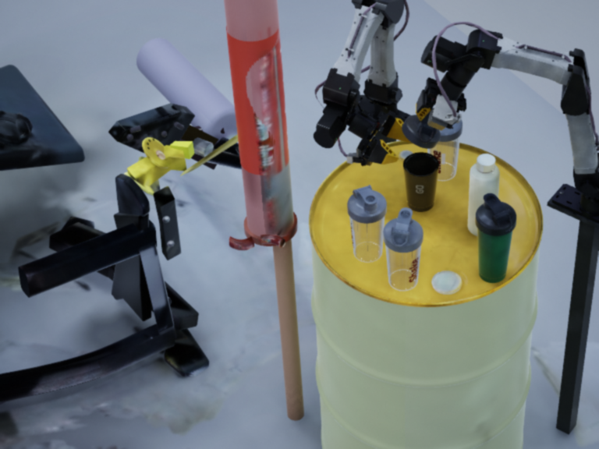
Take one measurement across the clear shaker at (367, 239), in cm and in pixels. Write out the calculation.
Real span ~ 7.4 cm
Endpoints: (351, 239), (382, 239)
Span in pixels = 382 - 351 = 31 px
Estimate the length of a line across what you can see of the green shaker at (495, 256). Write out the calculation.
Real span ~ 7.1 cm
Endpoints: (478, 255), (508, 257)
Span in pixels = sqrt((508 - 478)**2 + (257 - 255)**2) = 30 px
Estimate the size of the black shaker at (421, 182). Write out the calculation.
Real span ~ 15.0 cm
Endpoints: (421, 152), (421, 211)
Span in pixels = 211 - 152 = 59 px
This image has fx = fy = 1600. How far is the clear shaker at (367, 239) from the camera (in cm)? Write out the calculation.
Distance from the camera = focal length * real span / span in pixels = 1600 * 7.4 / 31 = 381.9 cm
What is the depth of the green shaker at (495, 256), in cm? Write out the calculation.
Distance from the camera = focal length * real span / span in pixels = 1600 * 7.1 / 30 = 378.7 cm
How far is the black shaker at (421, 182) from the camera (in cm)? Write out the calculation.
Distance from the camera = focal length * real span / span in pixels = 1600 * 15.0 / 59 = 406.8 cm
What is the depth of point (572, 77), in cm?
361.1
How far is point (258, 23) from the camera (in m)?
3.572
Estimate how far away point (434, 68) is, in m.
3.612
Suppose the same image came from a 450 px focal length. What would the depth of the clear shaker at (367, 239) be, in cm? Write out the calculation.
Distance from the camera = focal length * real span / span in pixels = 450 * 7.4 / 31 = 107.4 cm
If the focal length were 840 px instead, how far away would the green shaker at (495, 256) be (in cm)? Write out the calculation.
Distance from the camera = focal length * real span / span in pixels = 840 * 7.1 / 30 = 198.8 cm
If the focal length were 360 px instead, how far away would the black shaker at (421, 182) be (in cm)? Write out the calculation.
Distance from the camera = focal length * real span / span in pixels = 360 * 15.0 / 59 = 91.5 cm
